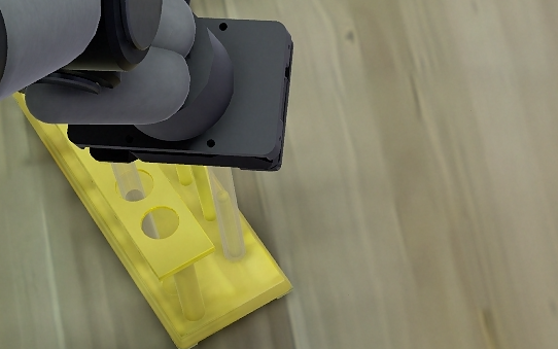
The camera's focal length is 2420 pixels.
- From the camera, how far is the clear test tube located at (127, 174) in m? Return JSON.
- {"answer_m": 1.41}
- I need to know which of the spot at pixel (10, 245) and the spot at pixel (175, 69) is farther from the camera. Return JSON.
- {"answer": "spot at pixel (10, 245)"}
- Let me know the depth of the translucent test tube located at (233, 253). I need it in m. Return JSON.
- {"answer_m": 1.49}
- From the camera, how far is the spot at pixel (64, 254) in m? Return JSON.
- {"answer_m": 1.53}
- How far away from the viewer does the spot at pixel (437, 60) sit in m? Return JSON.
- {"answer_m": 1.58}
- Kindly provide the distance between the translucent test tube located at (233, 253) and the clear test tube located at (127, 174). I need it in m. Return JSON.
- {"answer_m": 0.11}
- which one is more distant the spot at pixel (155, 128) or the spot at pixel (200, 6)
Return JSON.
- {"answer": "spot at pixel (200, 6)"}
